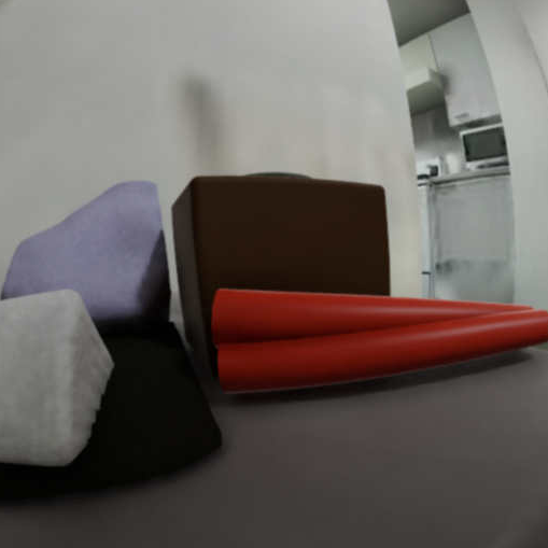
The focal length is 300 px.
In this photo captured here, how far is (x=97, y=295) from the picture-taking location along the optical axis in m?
0.11

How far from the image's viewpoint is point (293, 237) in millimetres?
108

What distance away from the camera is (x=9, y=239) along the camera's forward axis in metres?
0.30

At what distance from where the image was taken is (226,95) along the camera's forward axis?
1.363 feet

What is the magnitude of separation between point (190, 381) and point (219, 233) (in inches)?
1.89

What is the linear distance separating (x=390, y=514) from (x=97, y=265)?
14.1 centimetres

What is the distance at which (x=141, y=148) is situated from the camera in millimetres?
372

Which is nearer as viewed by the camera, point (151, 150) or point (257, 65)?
point (151, 150)

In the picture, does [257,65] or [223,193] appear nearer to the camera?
[223,193]

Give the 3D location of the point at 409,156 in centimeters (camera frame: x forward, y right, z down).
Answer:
(58.9, 29.7, -27.1)

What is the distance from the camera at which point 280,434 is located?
67 millimetres

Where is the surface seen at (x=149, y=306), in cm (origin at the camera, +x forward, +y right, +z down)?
(12.2, -5.4, 1.3)

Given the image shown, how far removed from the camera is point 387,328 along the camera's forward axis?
0.267ft

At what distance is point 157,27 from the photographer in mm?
352

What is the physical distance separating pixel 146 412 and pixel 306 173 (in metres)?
0.47

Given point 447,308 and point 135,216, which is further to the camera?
point 135,216

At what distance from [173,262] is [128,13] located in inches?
17.29
